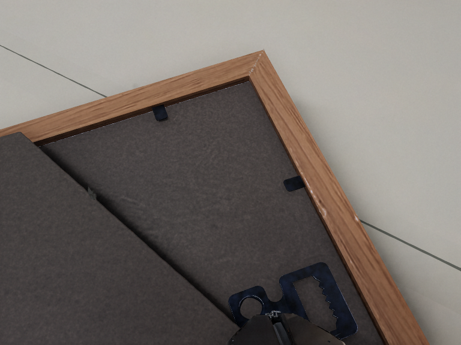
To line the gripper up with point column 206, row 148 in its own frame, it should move 2 cm to the left and 2 cm up.
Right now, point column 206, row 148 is 7 cm from the gripper tips.
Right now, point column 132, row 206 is 6 cm from the gripper tips.
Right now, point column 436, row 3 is 18 cm from the gripper tips.
